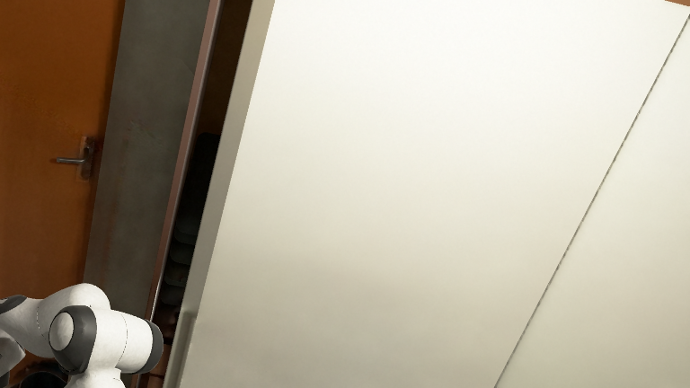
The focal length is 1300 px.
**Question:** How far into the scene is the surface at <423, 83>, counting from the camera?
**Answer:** 2.74m

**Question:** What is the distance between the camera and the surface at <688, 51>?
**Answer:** 2.65m

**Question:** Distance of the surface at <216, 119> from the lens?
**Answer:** 3.54m

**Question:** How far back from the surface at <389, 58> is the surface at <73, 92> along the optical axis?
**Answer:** 0.57m

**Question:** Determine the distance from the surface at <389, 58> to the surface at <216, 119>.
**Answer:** 0.95m

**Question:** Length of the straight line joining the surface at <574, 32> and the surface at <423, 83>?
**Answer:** 0.33m

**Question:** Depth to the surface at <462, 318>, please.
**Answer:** 3.23m

